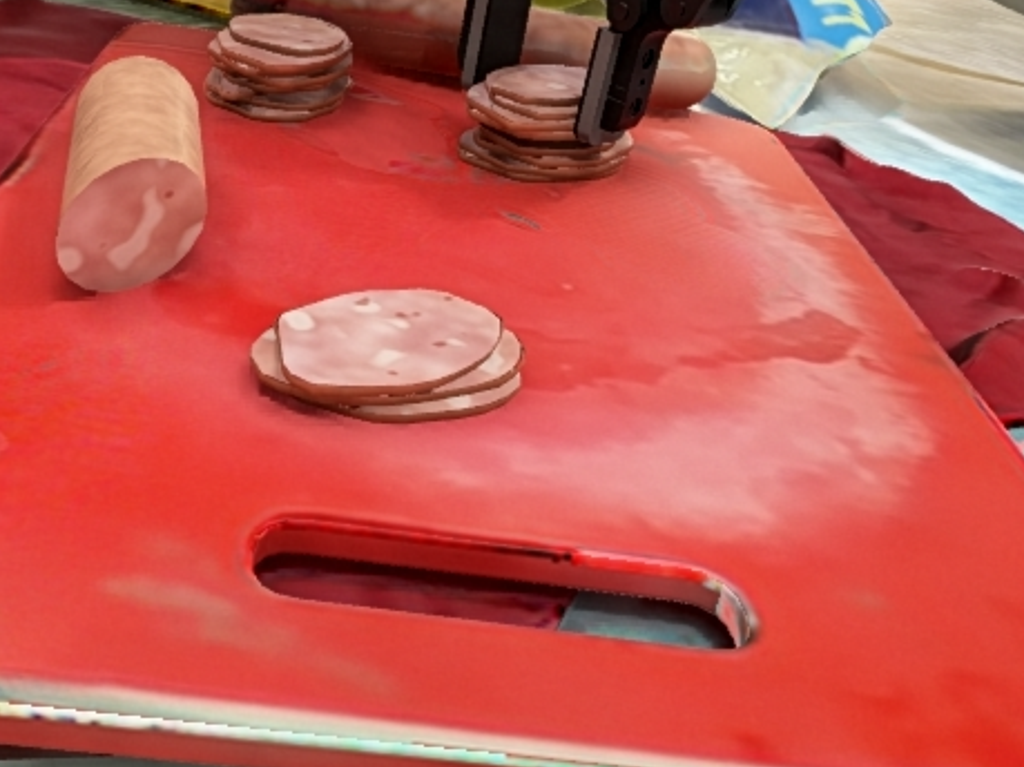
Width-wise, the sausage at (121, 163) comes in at 3.2cm.
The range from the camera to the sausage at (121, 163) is 27.5cm.
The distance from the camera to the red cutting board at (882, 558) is 24.8cm.
